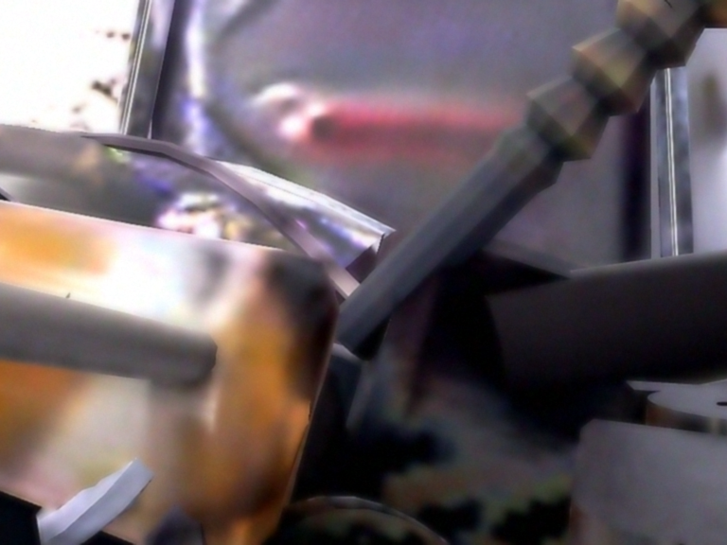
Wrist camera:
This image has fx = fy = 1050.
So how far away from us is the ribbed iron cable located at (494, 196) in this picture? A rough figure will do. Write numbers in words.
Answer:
fifteen centimetres
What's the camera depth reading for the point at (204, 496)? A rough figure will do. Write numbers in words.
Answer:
twelve centimetres
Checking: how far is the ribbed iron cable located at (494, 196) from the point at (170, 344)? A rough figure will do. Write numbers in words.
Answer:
six centimetres
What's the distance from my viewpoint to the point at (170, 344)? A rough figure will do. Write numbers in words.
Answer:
eleven centimetres
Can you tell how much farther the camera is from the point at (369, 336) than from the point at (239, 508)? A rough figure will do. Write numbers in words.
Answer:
four centimetres
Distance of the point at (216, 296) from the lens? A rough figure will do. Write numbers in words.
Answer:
twelve centimetres
